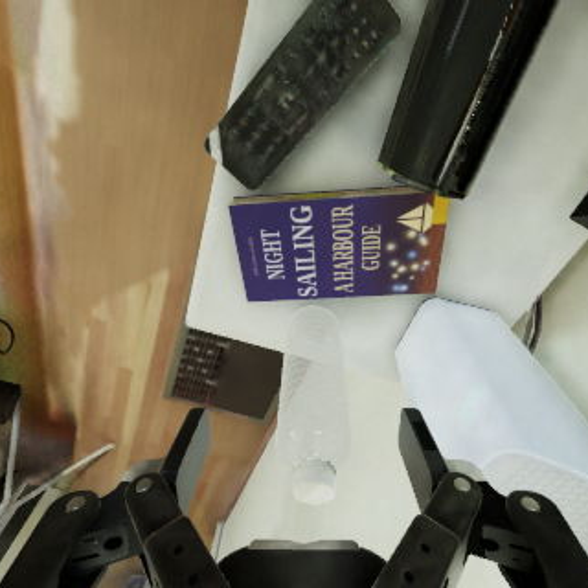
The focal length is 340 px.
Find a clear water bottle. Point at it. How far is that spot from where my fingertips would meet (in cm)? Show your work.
Where the fingertips would meet: at (304, 406), depth ≈ 16.8 cm
Clear water bottle: at (320, 397), depth ≈ 26.7 cm
Ahead = object depth - fingertip depth = 26.7 - 16.8 = 9.9 cm
Right of the fingertips ≈ 1.2 cm
Down from the fingertips ≈ 2.6 cm
Straight-line distance = √(ahead² + right² + down²) = √(9.9² + 1.2² + 2.6²) = 10.3 cm
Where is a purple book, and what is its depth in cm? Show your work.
Location: (381, 256)
Opposite edges: (237, 248), (444, 238)
Apparent span = √((444 - 237)² + (248 - 238)²) = 207 px
Actual span ≈ 19.1 cm
Depth = focal length × actual span / apparent span = 340 × 19.1 / 207 = 31.4 cm
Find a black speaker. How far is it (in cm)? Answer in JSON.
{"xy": [480, 41], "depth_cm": 19.5}
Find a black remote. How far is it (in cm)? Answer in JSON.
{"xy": [333, 32], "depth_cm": 23.2}
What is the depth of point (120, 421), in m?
1.50
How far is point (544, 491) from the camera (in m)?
0.23
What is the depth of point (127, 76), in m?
0.80
